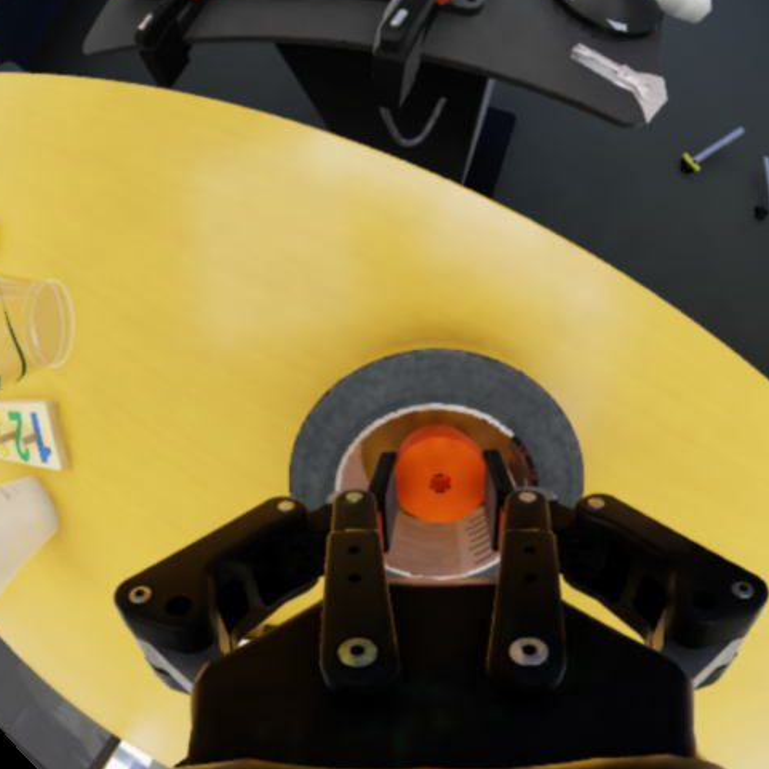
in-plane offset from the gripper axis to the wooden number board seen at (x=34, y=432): 0.301 m left; 0.014 m down.
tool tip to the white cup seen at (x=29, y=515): 0.327 m.
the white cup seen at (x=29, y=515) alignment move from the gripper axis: 0.317 m left; 0.078 m down.
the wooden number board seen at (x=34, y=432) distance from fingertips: 0.303 m.
